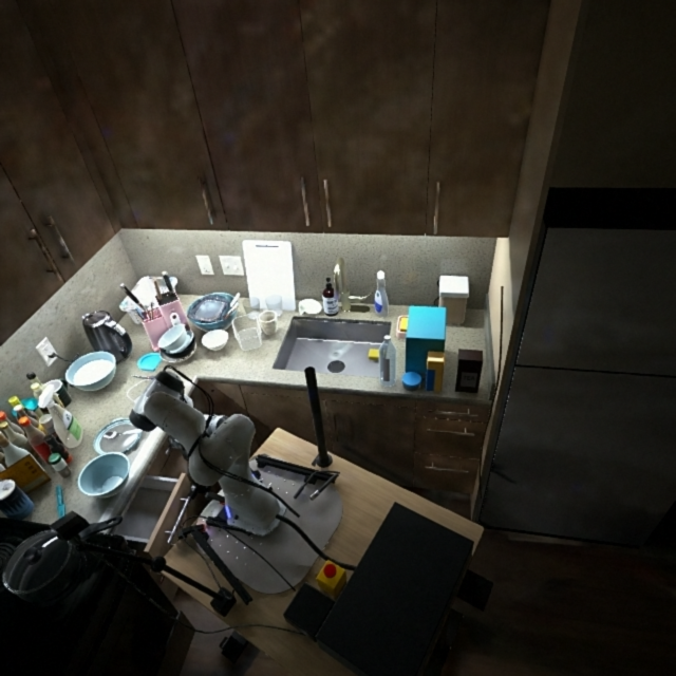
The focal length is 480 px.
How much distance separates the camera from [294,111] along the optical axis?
1.66m

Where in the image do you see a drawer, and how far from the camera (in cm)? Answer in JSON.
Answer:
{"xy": [458, 477], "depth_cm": 241.7}

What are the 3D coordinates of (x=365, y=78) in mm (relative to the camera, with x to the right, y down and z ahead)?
(90, -838, 1551)

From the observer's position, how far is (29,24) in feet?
5.22

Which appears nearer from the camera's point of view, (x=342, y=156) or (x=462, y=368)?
(x=342, y=156)

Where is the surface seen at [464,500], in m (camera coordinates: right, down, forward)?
(0.682, 0.876, 2.592)

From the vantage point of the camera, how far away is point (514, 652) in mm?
2048

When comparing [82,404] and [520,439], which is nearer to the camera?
[520,439]

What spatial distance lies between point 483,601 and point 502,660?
32.21 inches

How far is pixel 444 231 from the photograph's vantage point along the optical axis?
1859 millimetres

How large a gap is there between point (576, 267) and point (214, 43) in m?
1.34

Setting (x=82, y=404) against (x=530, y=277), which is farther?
(x=82, y=404)

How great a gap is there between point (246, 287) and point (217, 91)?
1.13 m

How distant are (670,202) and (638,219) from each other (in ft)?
0.51

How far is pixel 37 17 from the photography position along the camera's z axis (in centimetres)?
160.9

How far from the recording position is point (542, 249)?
138.2 centimetres

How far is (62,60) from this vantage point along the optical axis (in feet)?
5.54

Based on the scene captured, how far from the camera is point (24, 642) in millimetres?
1386

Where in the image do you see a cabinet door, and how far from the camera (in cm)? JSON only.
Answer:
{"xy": [482, 137], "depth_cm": 160.7}
